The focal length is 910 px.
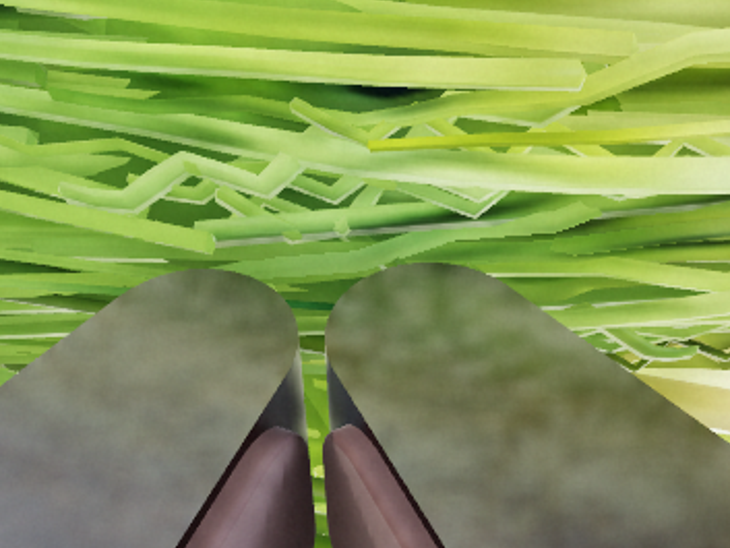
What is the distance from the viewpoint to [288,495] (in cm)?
8.6

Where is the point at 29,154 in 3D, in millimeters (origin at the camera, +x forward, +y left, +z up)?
(102, 38, 14)

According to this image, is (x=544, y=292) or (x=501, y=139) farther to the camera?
(x=544, y=292)

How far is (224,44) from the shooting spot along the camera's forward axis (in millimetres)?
95

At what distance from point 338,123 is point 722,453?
0.05 metres

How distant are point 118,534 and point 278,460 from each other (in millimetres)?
16

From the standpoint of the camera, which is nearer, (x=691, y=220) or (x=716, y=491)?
(x=716, y=491)

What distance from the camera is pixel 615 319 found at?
9.8 cm

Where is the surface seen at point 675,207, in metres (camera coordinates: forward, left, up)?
(0.094, -0.032, 0.007)

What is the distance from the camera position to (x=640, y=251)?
0.10 metres

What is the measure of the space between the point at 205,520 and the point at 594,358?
0.125 ft

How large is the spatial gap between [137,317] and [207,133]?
2.1 cm

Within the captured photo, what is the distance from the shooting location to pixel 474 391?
82 mm

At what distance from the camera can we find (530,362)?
8.5 cm

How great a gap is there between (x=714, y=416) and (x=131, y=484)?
0.07 meters

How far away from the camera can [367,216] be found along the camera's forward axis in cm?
9.6

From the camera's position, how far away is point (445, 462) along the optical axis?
77 millimetres

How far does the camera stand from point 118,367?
0.279ft

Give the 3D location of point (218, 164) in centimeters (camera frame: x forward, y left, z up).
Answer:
(9.6, 1.6, 1.2)

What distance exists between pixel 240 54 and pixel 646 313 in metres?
0.05
